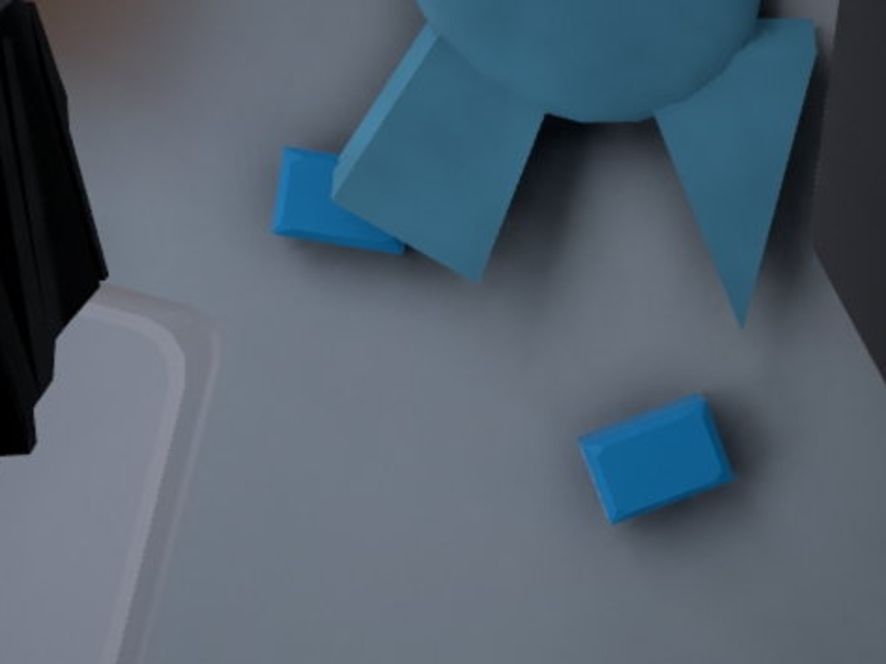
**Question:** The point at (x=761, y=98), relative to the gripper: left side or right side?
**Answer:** right

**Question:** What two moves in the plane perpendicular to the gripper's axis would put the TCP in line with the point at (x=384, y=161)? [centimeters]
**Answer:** 0.6 left; 2.1 down

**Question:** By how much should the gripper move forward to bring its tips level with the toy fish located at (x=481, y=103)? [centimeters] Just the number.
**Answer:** 4.6

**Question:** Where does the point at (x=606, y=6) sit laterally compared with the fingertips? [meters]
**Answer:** 0.016 right

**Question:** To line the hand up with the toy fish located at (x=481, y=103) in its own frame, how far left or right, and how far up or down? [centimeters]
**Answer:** 0.4 right; 1.6 down

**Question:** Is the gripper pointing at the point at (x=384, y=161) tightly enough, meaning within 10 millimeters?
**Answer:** no

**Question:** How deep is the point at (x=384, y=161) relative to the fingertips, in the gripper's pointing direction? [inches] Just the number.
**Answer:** 1.7

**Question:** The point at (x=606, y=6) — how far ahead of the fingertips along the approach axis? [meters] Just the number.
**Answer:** 0.051

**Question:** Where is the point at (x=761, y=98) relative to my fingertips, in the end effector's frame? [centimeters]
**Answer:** 3.3 right; 1.6 down; 4.8 forward

